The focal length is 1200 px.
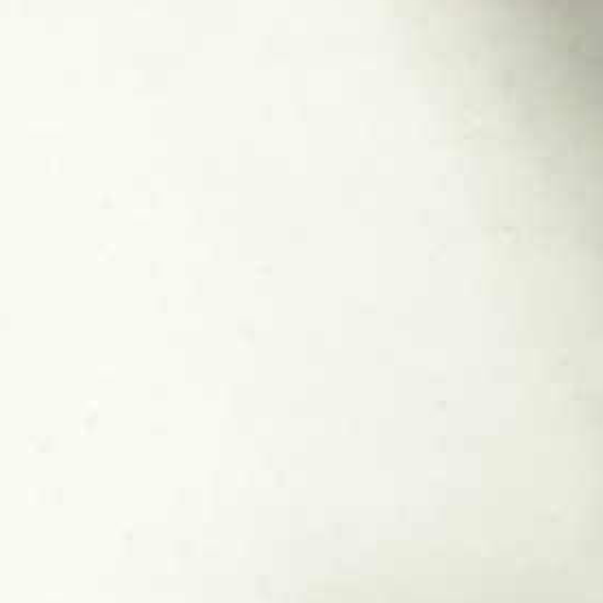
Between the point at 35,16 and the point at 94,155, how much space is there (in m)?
0.04

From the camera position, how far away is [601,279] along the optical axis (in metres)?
0.27

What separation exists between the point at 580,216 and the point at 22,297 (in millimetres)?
125

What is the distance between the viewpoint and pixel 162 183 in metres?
0.27

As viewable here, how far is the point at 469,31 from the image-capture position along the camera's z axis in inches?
11.89

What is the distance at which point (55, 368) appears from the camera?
24.6cm

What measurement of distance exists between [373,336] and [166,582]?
69 millimetres

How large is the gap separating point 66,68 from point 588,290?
0.13m

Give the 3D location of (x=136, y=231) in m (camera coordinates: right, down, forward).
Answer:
(-0.037, -0.015, 0.265)

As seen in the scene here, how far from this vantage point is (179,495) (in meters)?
0.24

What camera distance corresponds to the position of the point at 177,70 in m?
0.29

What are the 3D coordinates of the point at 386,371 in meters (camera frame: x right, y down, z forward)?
(0.018, 0.015, 0.254)

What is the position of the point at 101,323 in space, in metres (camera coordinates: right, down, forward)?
(-0.043, 0.005, 0.253)

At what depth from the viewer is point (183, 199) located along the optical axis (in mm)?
270

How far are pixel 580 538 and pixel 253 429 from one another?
0.07 meters

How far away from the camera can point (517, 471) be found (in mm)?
246

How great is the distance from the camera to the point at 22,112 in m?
0.28
